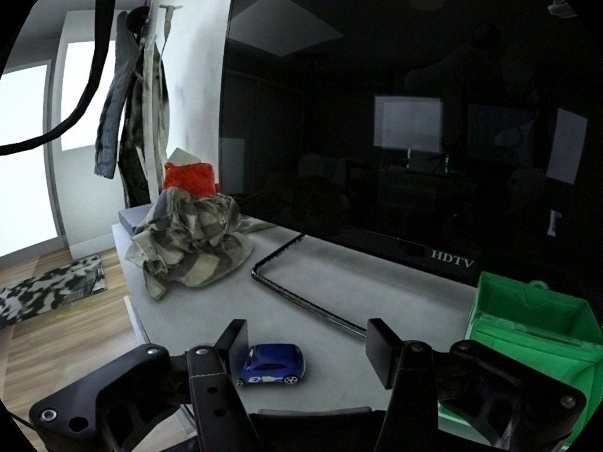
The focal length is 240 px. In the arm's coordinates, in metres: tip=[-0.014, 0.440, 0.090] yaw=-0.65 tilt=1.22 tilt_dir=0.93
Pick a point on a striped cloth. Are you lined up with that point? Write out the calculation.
Striped cloth: pixel (186, 249)
Spot straight below the gripper: (306, 398)
Offset right in the picture ≈ -0.158 m
Offset up in the picture ≈ 0.173 m
Picture right, in the arm's axes = (cos(yaw), sin(yaw)) = (cos(-0.65), sin(-0.65)) = (0.796, -0.605)
Picture up, in the arm's axes = (-sin(yaw), cos(yaw)) = (0.605, 0.796)
Move = offset right × picture right + offset up × picture up = -0.158 × (0.796, -0.605) + 0.173 × (0.605, 0.796) = (-0.021, 0.233) m
New position = tip + move = (-0.014, 0.440) + (-0.021, 0.233) = (-0.035, 0.673) m
Length of the move = √((-0.021)² + 0.233²) = 0.234 m
Lined up (within 0.02 m)? 0.234 ≥ 0.02, so no
